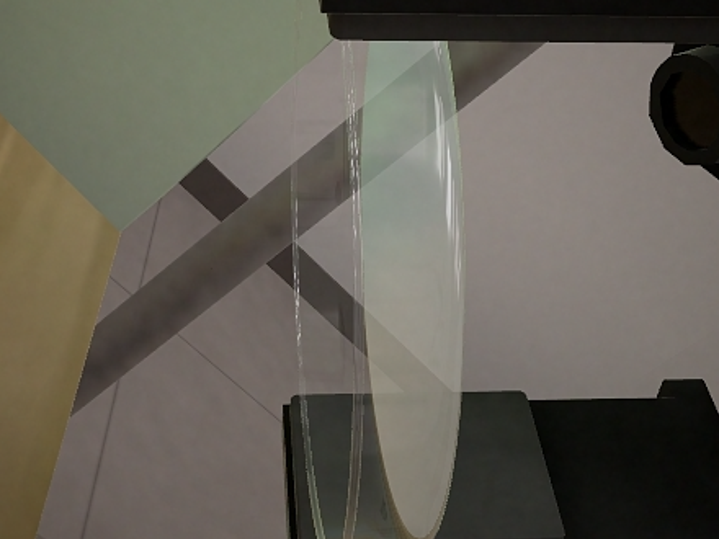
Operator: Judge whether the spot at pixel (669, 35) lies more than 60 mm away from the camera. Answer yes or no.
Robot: Yes.
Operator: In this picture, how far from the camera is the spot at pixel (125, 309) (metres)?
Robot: ~0.406 m.
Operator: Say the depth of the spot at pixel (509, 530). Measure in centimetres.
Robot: ~15.1 cm.
